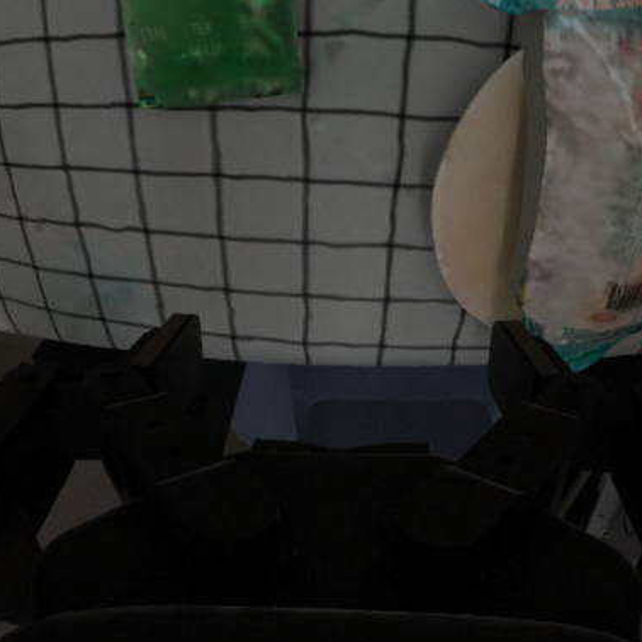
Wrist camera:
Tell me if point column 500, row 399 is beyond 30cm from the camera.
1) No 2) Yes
1)
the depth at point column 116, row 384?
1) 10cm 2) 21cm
1)
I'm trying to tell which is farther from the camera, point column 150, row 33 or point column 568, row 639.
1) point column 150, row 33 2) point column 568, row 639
1)
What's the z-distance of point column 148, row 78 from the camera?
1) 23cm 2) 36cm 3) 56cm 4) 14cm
1)
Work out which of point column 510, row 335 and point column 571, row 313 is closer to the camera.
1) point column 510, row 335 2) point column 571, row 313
1)
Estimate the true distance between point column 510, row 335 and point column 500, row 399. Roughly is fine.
2cm
